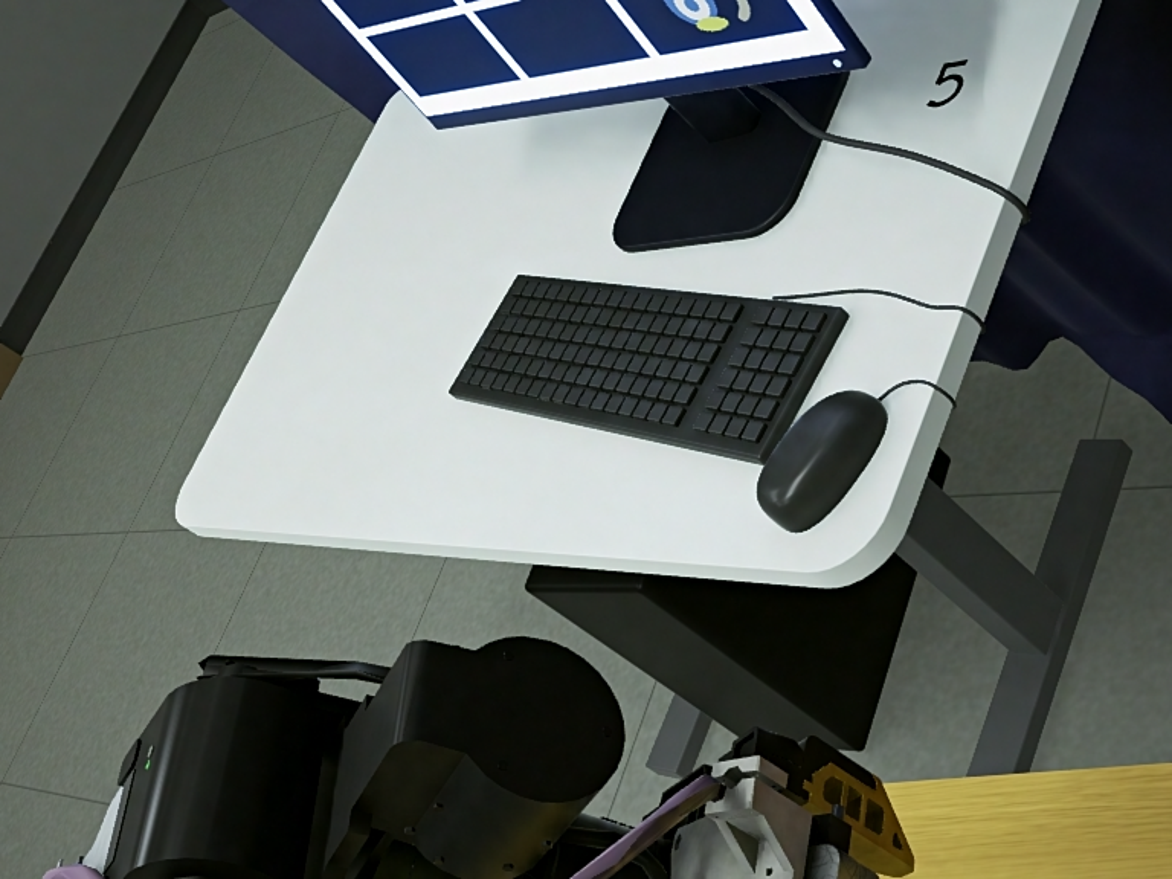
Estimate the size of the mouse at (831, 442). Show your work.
Physical size ~ 11.3 cm
Endpoints: (772, 521), (868, 393)
Size in pixels = sqrt((868 - 772)**2 + (521 - 393)**2) = 160 px
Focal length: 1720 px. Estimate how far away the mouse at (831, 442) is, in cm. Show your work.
Depth = focal length * physical size / size in pixels = 1720 * 11.3 / 160 = 121.5 cm
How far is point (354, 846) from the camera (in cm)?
53.8
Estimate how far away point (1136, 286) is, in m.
1.986
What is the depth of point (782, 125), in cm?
147.6
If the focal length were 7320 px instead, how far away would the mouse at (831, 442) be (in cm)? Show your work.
Depth = focal length * physical size / size in pixels = 7320 * 11.3 / 160 = 517.0 cm
